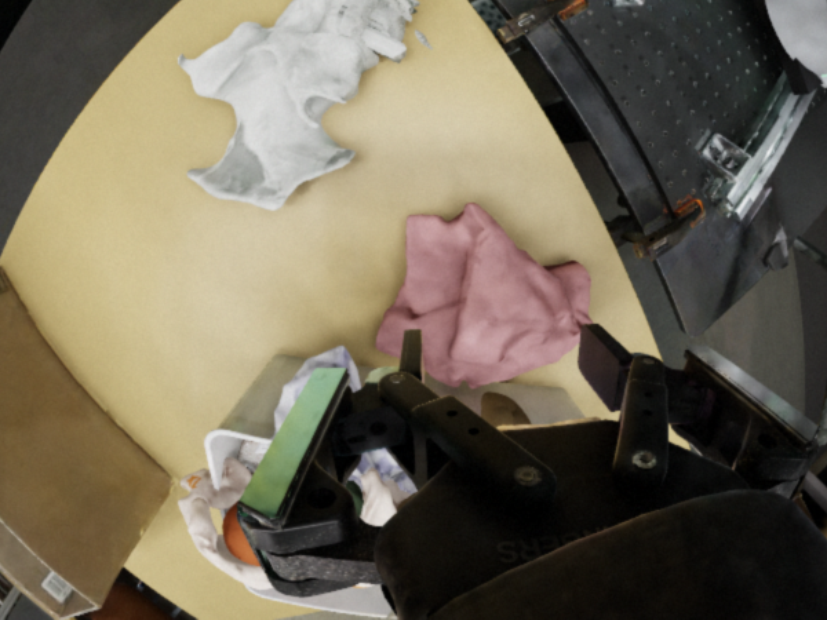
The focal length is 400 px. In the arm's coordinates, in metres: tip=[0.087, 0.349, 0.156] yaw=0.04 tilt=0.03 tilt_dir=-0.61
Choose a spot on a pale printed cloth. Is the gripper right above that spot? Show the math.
Pale printed cloth: at (203, 531)
Where the gripper would land: (453, 242)
Gap right in the image ≈ -0.216 m
Gap up in the image ≈ -0.175 m
Image right, in the arm's axes = (cos(yaw), sin(yaw)) = (cos(0.04), sin(0.04)) = (0.999, 0.040)
Image up, in the arm's axes = (-sin(yaw), cos(yaw)) = (-0.040, 0.999)
Move = gap right × image right + gap up × image up = -0.216 × (0.999, 0.040) + (-0.175) × (-0.040, 0.999) = (-0.209, -0.183) m
New position = tip + move = (0.087, 0.349) + (-0.209, -0.183) = (-0.122, 0.166) m
Distance to move = √((-0.209)² + (-0.183)²) = 0.278 m
Lined up (within 0.02 m)? 0.278 ≥ 0.02, so no
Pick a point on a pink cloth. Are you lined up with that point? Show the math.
Pink cloth: at (524, 313)
Where the gripper would land: (453, 242)
Gap right in the image ≈ 0.056 m
Gap up in the image ≈ -0.053 m
Image right, in the arm's axes = (cos(yaw), sin(yaw)) = (cos(0.04), sin(0.04)) = (0.999, 0.040)
Image up, in the arm's axes = (-sin(yaw), cos(yaw)) = (-0.040, 0.999)
Move = gap right × image right + gap up × image up = 0.056 × (0.999, 0.040) + (-0.053) × (-0.040, 0.999) = (0.058, -0.051) m
New position = tip + move = (0.087, 0.349) + (0.058, -0.051) = (0.145, 0.298) m
Distance to move = √(0.058² + (-0.051)²) = 0.077 m
Lined up (within 0.02 m)? 0.077 ≥ 0.02, so no
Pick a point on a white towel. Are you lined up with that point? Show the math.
White towel: at (319, 70)
Where the gripper would land: (453, 242)
Gap right in the image ≈ -0.117 m
Gap up in the image ≈ 0.165 m
Image right, in the arm's axes = (cos(yaw), sin(yaw)) = (cos(0.04), sin(0.04)) = (0.999, 0.040)
Image up, in the arm's axes = (-sin(yaw), cos(yaw)) = (-0.040, 0.999)
Move = gap right × image right + gap up × image up = -0.117 × (0.999, 0.040) + 0.165 × (-0.040, 0.999) = (-0.123, 0.160) m
New position = tip + move = (0.087, 0.349) + (-0.123, 0.160) = (-0.036, 0.509) m
Distance to move = √((-0.123)² + 0.160²) = 0.202 m
Lined up (within 0.02 m)? 0.202 ≥ 0.02, so no
